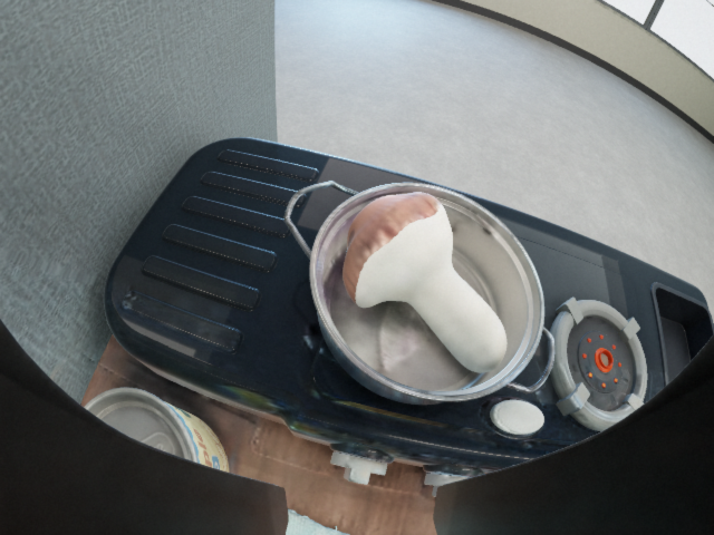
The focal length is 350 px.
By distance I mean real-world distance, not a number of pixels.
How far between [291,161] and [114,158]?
0.113 metres

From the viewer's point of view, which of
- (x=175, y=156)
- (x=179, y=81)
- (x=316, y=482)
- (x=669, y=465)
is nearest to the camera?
(x=669, y=465)

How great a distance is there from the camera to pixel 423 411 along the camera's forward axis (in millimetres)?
143

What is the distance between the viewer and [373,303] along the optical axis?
0.454 feet

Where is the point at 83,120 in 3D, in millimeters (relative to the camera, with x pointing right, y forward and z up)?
(-135, 124, 72)

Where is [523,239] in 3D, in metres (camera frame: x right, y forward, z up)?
(0.106, 0.205, 0.018)

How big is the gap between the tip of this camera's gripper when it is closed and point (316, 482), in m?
0.108

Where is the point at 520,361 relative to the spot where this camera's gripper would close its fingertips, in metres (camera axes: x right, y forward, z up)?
(0.061, 0.048, 0.022)

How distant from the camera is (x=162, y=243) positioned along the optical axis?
0.175 m

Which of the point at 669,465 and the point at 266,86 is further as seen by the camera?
the point at 266,86

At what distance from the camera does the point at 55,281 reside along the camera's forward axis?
134mm

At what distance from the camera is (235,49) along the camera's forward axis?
23.9 cm

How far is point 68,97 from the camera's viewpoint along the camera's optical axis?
0.358 feet

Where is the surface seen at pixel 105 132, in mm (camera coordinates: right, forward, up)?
(-134, 143, 72)

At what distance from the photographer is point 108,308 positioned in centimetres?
15.2

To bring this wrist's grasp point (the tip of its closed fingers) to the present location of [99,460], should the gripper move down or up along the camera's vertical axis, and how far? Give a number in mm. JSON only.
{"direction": "up", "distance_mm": 43}

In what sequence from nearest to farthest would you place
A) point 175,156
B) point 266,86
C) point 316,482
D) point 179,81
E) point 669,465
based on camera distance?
point 669,465, point 316,482, point 179,81, point 175,156, point 266,86

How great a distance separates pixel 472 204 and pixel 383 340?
0.076 m

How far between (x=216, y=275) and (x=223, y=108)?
0.559 ft

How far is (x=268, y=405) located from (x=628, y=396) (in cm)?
19.6

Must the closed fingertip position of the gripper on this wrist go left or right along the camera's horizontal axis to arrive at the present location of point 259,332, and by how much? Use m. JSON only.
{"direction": "left", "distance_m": 0.047}

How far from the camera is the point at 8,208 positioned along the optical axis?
0.095 m

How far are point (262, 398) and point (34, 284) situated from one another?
0.129 m

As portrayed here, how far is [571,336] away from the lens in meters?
0.169

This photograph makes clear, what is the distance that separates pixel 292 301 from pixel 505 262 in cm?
10.4

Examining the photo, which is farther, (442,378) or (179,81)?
(179,81)
